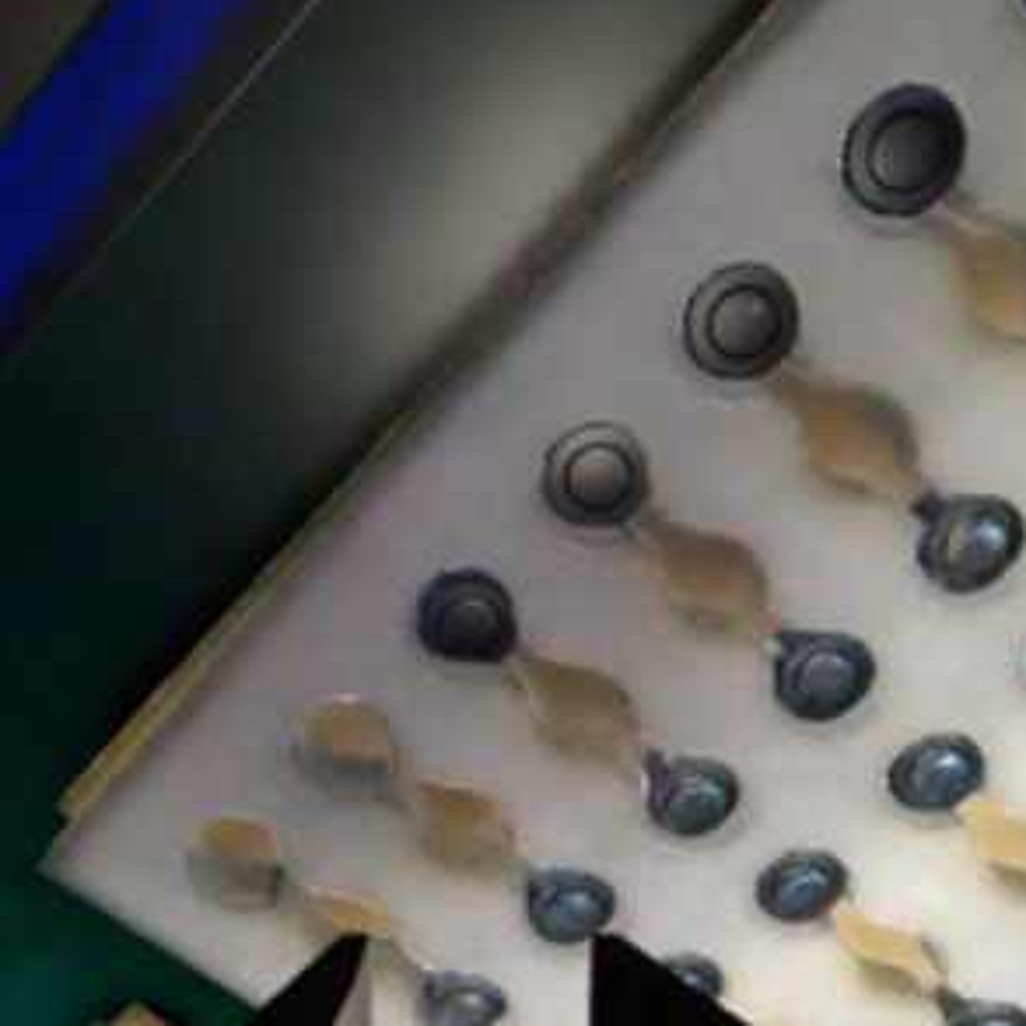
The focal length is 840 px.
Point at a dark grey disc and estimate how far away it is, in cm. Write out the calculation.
Location: (614, 488)
Edges: (540, 474), (646, 474)
Span in the image = 646 - 540 = 106 px
Actual span ≈ 1.2 cm
Depth = focal length * actual span / span in the image = 840 * 1.2 / 106 = 9.5 cm
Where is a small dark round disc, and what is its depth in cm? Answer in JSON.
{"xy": [460, 614], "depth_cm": 9.8}
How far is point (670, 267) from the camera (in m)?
0.088
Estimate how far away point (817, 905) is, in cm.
11.1
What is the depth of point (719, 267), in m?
0.088
